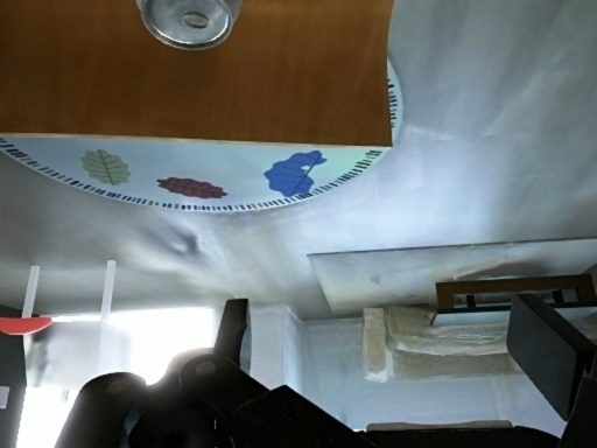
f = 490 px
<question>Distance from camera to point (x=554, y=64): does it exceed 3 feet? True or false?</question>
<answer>true</answer>
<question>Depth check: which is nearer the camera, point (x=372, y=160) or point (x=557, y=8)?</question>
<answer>point (x=557, y=8)</answer>
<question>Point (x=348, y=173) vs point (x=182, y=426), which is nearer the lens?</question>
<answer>point (x=182, y=426)</answer>
